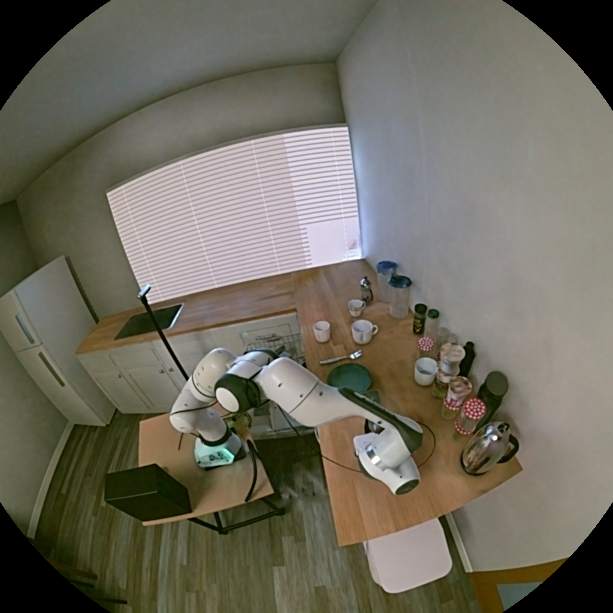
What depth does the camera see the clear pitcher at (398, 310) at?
~1308 millimetres.
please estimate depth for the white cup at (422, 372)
~982 millimetres.
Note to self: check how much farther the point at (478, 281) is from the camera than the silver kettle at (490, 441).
~247 millimetres.
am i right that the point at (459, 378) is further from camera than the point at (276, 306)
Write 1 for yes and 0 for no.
0
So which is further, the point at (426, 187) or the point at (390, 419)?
The point at (426, 187).
